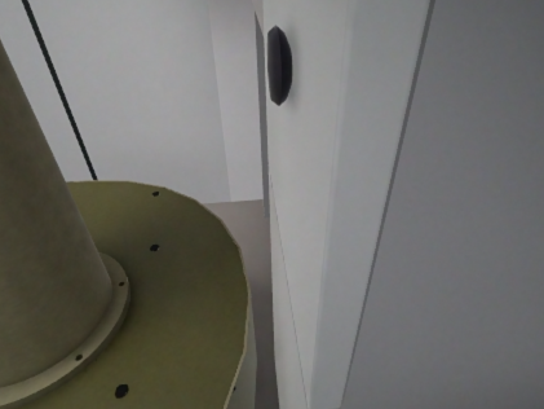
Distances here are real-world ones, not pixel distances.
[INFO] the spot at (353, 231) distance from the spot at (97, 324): 38.1 centimeters
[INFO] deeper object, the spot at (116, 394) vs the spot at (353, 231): the spot at (116, 394)
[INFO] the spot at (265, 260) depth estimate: 93.6 centimeters
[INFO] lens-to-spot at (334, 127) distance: 7.2 centimeters
